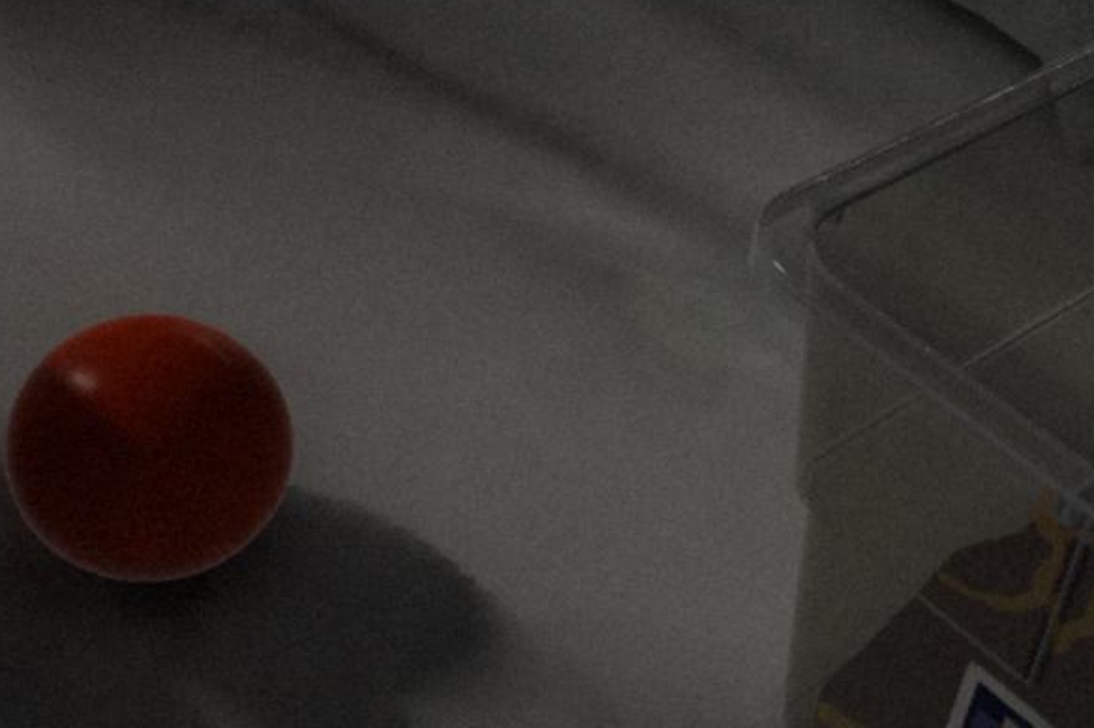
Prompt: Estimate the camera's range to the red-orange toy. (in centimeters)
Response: 33.9

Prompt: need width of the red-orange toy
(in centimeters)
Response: 5.2

